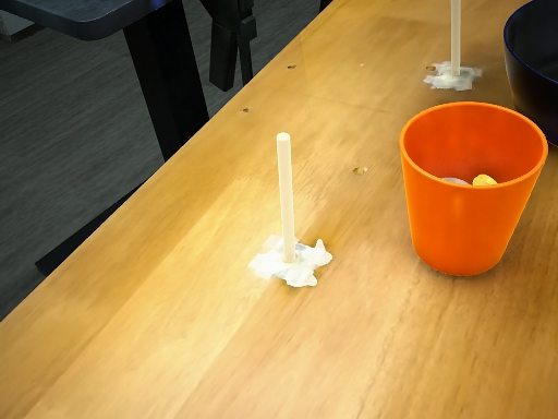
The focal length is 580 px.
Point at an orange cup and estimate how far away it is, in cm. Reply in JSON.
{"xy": [480, 142], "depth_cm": 35.2}
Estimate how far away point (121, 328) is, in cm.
35.4
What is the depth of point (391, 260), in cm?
36.9
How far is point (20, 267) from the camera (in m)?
1.47
